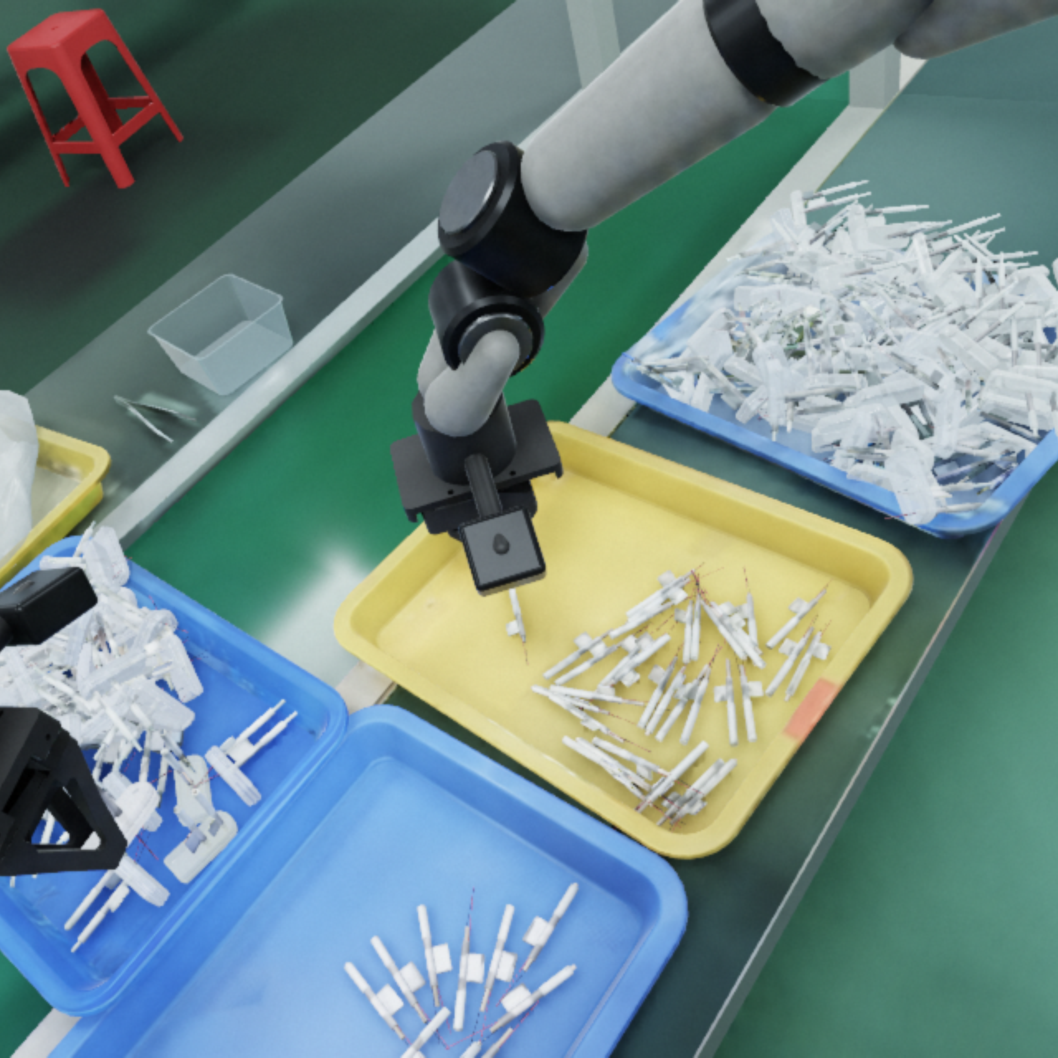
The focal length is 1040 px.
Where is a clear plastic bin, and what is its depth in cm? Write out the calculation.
Position in the image: (237, 314)
Opposite edges: (178, 369), (276, 294)
Size in the image = √((276 - 178)² + (369 - 294)²) = 123 px
Physical size ≈ 13.4 cm
Depth = focal length · physical size / size in the image = 1040 · 13.4 / 123 = 113.3 cm
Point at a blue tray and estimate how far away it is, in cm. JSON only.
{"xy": [442, 805], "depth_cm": 66.6}
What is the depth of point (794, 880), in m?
0.58
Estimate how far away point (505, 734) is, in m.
0.65
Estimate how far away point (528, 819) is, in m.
0.62
